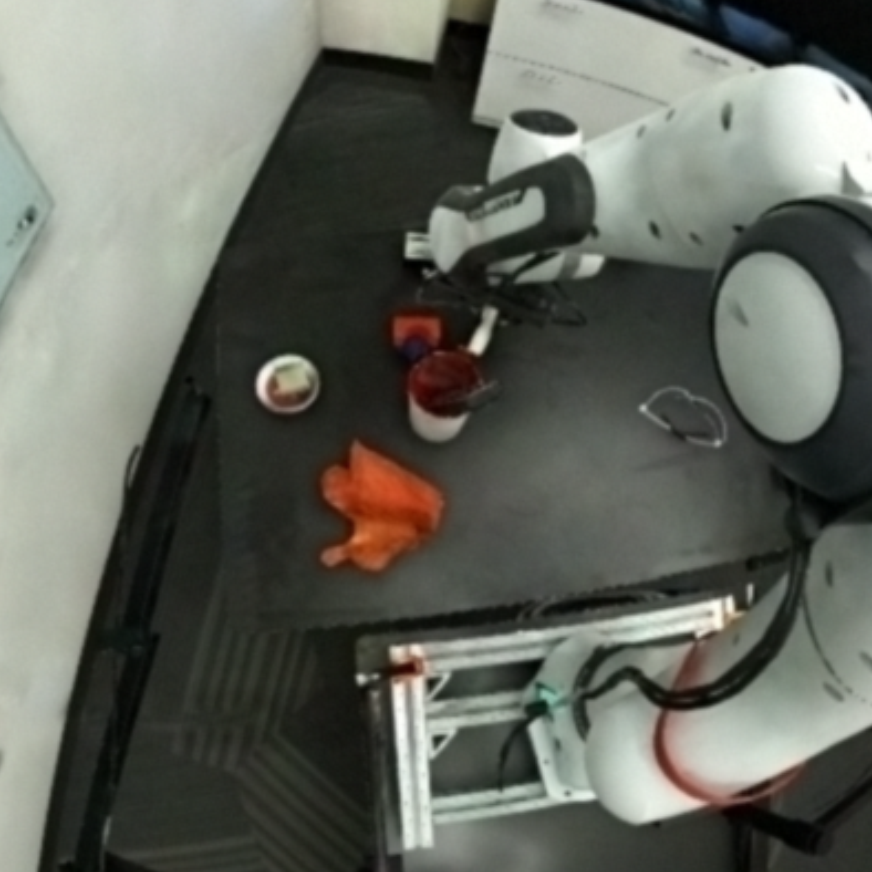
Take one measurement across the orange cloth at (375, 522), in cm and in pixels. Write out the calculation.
Physical size: about 13.6 cm
Edges: (323, 491), (415, 546)
Size in the image = sqrt((415 - 323)^2 + (546 - 491)^2) = 107 px
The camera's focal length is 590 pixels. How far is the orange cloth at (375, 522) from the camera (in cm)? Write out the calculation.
Depth = focal length * physical size / size in the image = 590 * 13.6 / 107 = 75.0 cm
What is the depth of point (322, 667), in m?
1.490
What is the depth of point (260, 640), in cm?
150.8
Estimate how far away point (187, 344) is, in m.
1.679
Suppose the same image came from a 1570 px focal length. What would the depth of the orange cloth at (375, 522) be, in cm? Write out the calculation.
Depth = focal length * physical size / size in the image = 1570 * 13.6 / 107 = 199.6 cm
